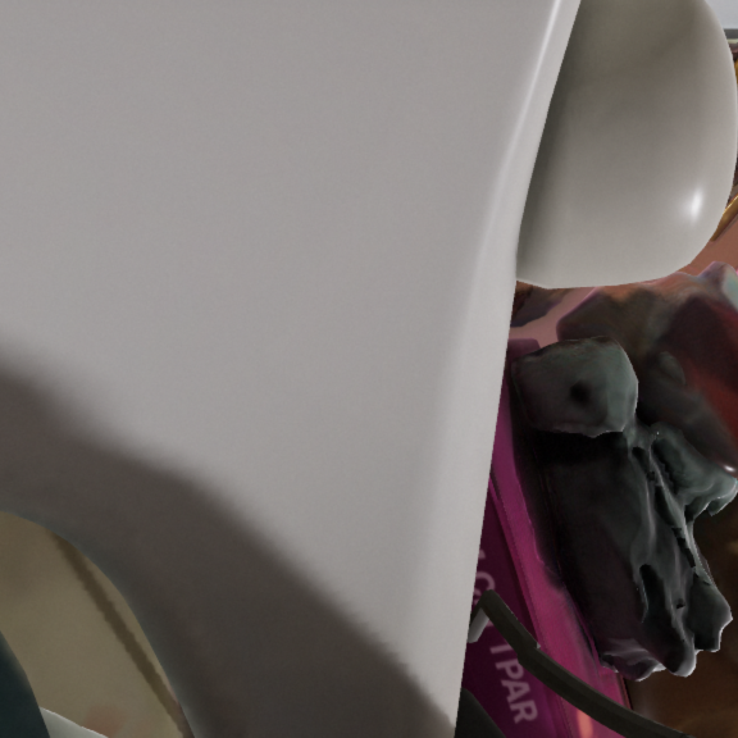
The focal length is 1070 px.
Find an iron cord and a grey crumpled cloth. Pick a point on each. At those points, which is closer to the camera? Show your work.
Iron cord: pixel (639, 724), depth ≈ 16.0 cm
Grey crumpled cloth: pixel (652, 486), depth ≈ 49.4 cm
Depths: 16.0 < 49.4
Closer: iron cord
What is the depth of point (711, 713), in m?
0.569
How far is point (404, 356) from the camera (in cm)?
4.1
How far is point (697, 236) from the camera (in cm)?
4.1
